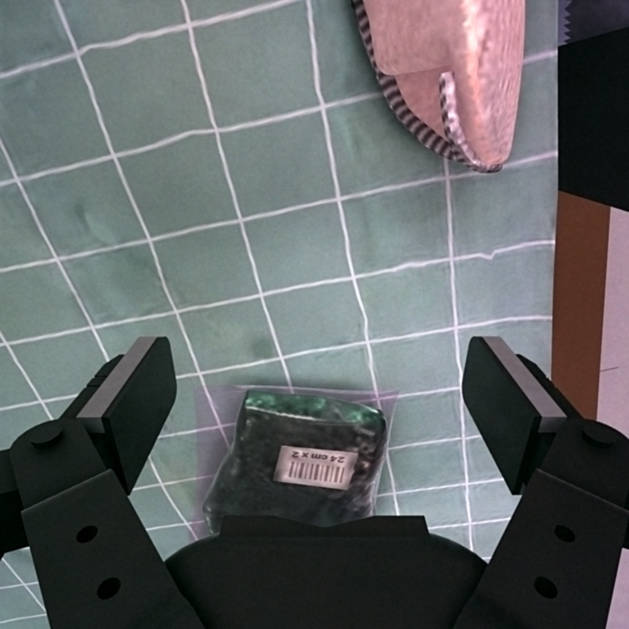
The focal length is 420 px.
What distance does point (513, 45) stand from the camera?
0.13m

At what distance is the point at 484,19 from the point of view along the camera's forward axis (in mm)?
118

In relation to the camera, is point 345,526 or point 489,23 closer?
point 345,526

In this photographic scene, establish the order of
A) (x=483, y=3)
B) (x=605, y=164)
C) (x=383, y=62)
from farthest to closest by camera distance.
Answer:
(x=605, y=164)
(x=383, y=62)
(x=483, y=3)

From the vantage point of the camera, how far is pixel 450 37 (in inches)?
4.85

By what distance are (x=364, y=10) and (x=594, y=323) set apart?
0.84 m

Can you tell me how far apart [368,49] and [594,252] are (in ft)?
2.47

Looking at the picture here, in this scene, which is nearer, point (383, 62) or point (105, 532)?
point (105, 532)

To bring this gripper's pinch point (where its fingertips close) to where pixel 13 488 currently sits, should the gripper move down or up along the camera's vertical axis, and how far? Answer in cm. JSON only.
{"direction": "down", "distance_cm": 1.8}

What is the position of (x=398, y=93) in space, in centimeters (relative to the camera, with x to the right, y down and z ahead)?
(3.4, -8.8, 16.7)

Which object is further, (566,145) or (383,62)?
(566,145)

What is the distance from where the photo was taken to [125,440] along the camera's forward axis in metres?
0.09

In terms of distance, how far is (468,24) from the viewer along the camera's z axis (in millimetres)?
119

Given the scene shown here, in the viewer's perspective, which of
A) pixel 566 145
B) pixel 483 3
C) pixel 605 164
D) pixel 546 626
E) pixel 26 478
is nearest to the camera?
pixel 546 626

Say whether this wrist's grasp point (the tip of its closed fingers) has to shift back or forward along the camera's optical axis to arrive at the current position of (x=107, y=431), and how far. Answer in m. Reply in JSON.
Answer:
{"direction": "back", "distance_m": 0.042}

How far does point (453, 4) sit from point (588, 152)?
0.37 meters

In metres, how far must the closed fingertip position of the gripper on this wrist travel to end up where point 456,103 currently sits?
0.09

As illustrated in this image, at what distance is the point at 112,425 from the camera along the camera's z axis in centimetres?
8.6

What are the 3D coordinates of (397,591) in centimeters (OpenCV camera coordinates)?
(1.1, 3.5, 5.3)

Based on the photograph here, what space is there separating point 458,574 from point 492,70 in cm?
13.2

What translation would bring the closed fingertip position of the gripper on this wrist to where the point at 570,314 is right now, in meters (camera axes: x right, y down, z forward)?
(0.486, -0.012, 0.669)

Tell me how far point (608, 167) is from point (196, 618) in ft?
1.52

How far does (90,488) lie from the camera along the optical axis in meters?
0.06

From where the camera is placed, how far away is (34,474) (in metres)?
0.07

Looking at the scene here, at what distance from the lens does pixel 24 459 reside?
0.07m

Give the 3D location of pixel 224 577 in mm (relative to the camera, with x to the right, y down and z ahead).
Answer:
(-12, 35, 55)

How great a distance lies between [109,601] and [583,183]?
499 mm
